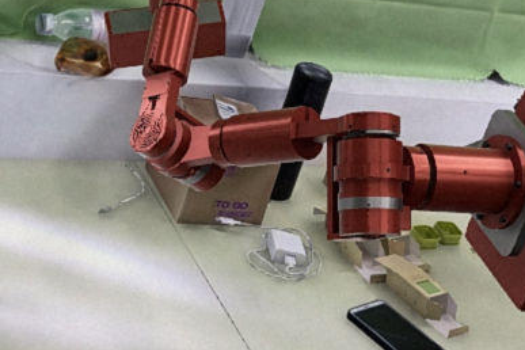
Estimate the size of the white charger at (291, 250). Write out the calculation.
Actual size ≈ 6.2 cm
Opposite edges: (267, 244), (306, 254)
Size in the image = √((306 − 267)² + (254 − 244)²) = 40 px
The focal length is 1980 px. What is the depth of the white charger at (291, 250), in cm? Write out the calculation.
Distance from the camera = focal length × actual size / size in the image = 1980 × 6.2 / 40 = 306.9 cm
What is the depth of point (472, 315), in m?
3.018
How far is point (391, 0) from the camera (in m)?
3.255
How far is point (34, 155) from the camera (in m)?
2.945
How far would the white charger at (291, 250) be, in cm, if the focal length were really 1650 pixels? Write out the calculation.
Distance from the camera = focal length × actual size / size in the image = 1650 × 6.2 / 40 = 255.8 cm
